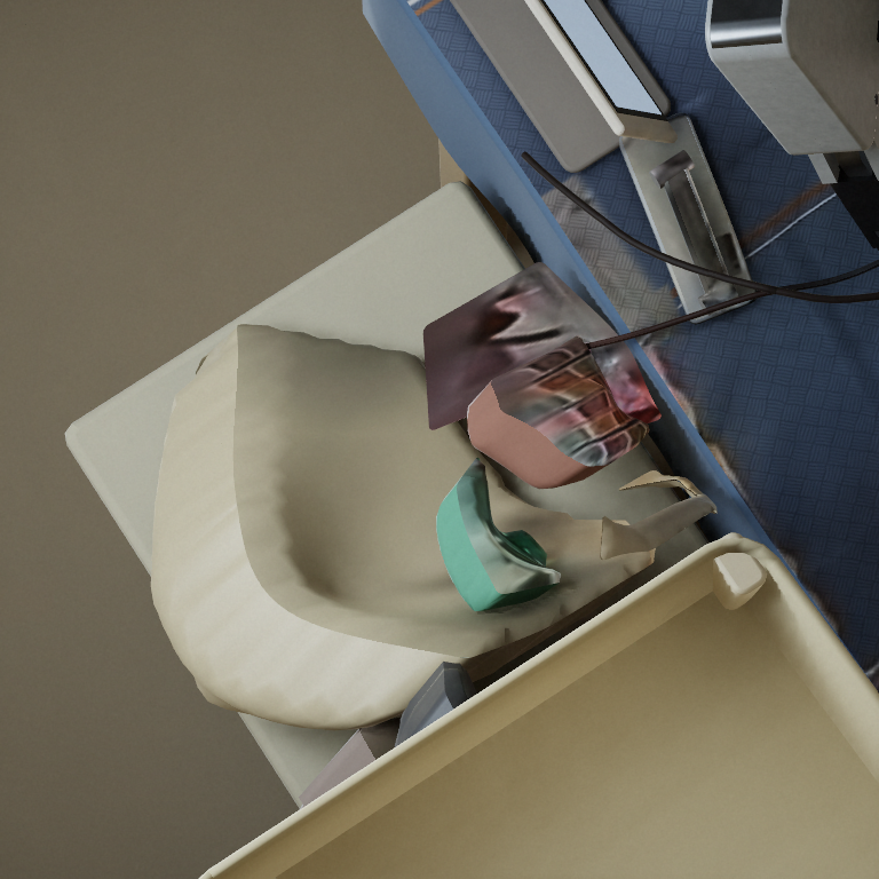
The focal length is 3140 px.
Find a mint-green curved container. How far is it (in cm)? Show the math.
Position in the image: (475, 559)
Edges: (447, 495), (524, 603)
Size in pixels = sqrt((524 - 447)^2 + (603 - 495)^2) = 133 px
Real size ≈ 7.3 cm
Distance from the camera = focal length * real size / size in pixels = 3140 * 7.3 / 133 = 172.3 cm
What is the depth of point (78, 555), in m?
2.52
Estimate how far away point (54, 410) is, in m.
2.54
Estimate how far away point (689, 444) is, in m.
1.79
